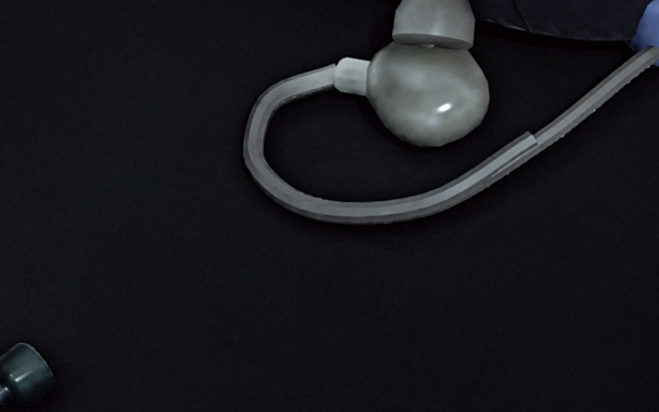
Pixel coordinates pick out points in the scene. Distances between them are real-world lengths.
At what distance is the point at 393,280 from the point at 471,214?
0.02 m

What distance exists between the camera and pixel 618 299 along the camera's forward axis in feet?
1.27

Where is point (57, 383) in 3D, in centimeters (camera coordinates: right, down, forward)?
(-4.0, 2.6, 39.4)

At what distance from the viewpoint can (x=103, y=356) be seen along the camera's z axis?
0.40m

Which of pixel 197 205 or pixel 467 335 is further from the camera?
pixel 197 205

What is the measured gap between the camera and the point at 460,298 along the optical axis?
15.41 inches

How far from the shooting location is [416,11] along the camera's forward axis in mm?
407

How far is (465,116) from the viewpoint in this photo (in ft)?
1.33

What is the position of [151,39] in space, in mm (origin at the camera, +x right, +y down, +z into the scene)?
(-29, -27, 439)

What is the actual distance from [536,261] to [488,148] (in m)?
0.03

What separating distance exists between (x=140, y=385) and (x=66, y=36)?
7.7 cm

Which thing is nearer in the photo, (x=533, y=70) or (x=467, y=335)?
(x=467, y=335)

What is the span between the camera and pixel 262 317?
0.40m

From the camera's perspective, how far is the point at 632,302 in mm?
385

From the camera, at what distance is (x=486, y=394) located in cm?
37.9
